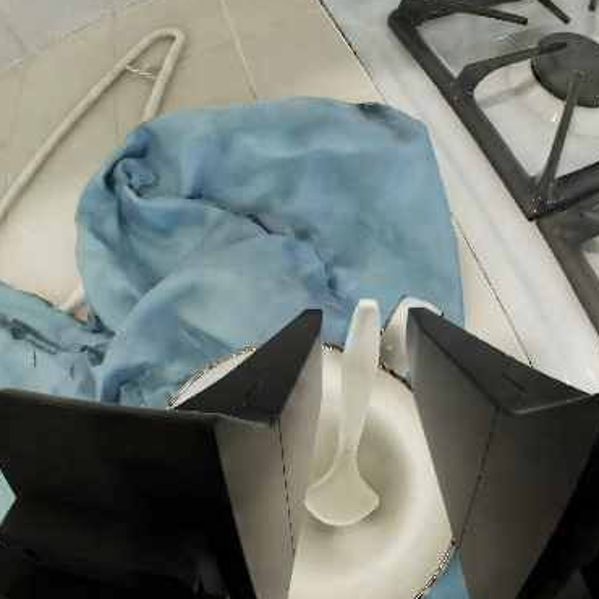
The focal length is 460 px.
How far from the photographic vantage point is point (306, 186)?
9.36 inches

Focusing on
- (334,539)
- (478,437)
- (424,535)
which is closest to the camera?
(478,437)

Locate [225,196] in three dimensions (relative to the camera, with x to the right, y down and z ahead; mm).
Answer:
(-45, -61, 265)

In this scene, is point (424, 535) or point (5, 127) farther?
point (5, 127)

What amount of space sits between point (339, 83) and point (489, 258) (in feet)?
0.529

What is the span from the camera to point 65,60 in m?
0.367

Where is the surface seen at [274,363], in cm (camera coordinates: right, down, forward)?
(-0.4, 1.1, 7.7)

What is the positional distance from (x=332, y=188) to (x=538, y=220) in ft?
0.412

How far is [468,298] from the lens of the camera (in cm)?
23.1

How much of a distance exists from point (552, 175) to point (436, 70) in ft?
0.418

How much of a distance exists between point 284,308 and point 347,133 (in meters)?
0.103

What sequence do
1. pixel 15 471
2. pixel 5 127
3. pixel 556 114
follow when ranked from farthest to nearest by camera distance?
pixel 5 127 → pixel 556 114 → pixel 15 471

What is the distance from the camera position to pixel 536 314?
226mm

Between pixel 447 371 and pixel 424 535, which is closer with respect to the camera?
pixel 447 371

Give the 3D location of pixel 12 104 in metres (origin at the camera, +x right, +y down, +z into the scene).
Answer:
(-0.291, -0.179, 0.362)

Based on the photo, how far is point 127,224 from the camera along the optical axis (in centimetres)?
26.9

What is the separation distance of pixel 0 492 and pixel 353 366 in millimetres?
204

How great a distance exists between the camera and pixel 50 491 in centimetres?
4.4

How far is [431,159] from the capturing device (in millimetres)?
211

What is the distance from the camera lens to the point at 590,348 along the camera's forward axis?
21.7 centimetres

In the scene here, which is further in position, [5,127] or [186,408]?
[5,127]

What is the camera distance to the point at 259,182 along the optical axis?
0.818 ft

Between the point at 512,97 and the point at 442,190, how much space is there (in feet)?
0.579
